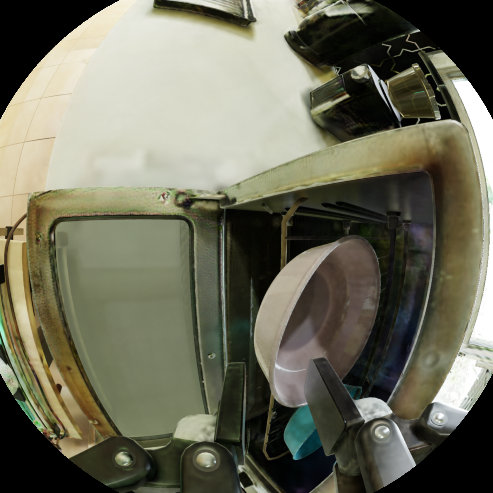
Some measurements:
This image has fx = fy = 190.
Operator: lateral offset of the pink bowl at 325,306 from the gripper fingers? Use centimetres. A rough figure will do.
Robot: right 5 centimeters
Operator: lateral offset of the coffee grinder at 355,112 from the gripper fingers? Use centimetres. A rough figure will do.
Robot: right 21 centimeters
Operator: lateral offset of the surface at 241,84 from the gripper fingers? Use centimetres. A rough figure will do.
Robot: left 2 centimeters
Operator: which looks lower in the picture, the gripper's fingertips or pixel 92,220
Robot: the gripper's fingertips
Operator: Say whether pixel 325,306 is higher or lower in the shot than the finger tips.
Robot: higher
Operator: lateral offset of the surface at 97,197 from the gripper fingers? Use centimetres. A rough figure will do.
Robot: left 14 centimeters
